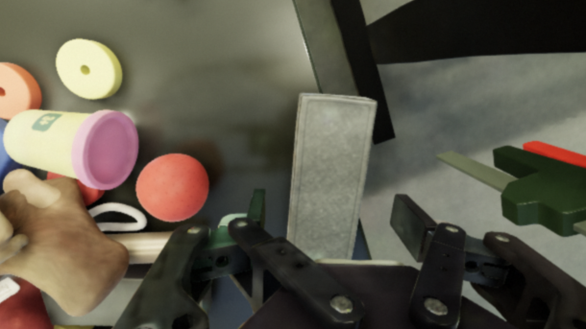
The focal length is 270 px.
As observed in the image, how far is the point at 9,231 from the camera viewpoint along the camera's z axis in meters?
0.15

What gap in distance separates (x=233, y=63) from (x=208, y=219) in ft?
0.41

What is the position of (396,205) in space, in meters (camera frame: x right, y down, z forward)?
(0.061, 0.024, 0.160)

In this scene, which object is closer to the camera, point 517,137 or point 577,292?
point 577,292

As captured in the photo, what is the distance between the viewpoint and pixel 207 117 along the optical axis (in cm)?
19.7

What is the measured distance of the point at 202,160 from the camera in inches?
8.16

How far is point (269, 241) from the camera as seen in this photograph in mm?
98

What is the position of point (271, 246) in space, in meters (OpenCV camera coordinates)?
(-0.008, 0.029, 0.095)

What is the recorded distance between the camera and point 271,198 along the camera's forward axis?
0.717ft

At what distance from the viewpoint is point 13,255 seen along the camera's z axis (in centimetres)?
15.5

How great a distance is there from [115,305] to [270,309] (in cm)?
20.7

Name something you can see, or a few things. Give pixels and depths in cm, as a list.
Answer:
- small yellow disc [93,64]: 17.4 cm
- red toy fruit [177,186]: 16.9 cm
- brown plush toy [34,240]: 16.5 cm
- long gray block [329,131]: 17.3 cm

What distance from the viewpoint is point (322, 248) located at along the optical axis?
0.658ft

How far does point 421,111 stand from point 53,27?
965 millimetres

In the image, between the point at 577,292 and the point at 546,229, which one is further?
the point at 546,229

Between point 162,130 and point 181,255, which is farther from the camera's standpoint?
point 162,130

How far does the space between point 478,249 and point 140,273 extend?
228 mm

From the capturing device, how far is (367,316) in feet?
0.25
